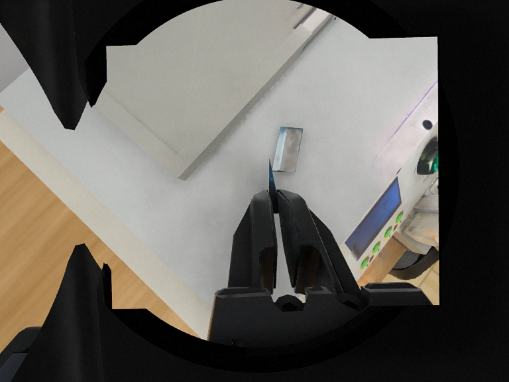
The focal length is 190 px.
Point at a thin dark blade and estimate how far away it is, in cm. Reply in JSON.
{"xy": [274, 201], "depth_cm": 10.7}
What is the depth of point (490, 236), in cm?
1.2
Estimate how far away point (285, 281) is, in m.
0.138
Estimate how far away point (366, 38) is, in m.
0.164
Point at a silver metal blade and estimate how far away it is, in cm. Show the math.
Location: (286, 153)
Endpoints: (283, 171), (291, 127)
Apparent size = √((291 − 283)² + (171 − 127)²) = 45 px
True size ≈ 3.7 cm
Depth = focal length × true size ÷ apparent size = 190 × 3.7 ÷ 45 = 15.6 cm
